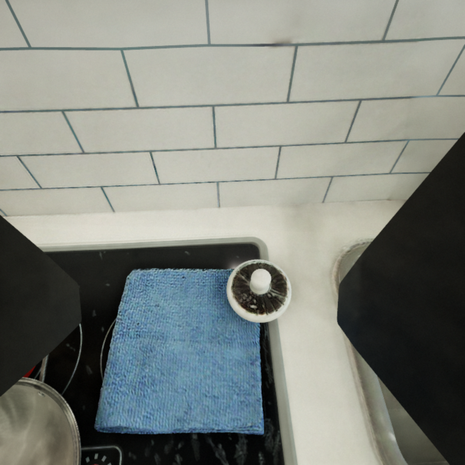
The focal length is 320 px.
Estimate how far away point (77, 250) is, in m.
0.270
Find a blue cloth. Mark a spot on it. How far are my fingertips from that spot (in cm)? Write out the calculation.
Where the fingertips would meet: pixel (209, 301), depth: about 8.9 cm
Blue cloth: pixel (200, 368), depth: about 21.2 cm
Forward = object depth - fingertip depth = 21.2 - 8.9 = 12.3 cm
Right of the fingertips: about -1.5 cm
Down from the fingertips: about 7.2 cm
Distance = sqrt(forward^2 + right^2 + down^2) = sqrt(12.3^2 + (-1.5)^2 + 7.2^2) = 14.3 cm
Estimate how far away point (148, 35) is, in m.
0.172
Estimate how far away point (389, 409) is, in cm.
26.5
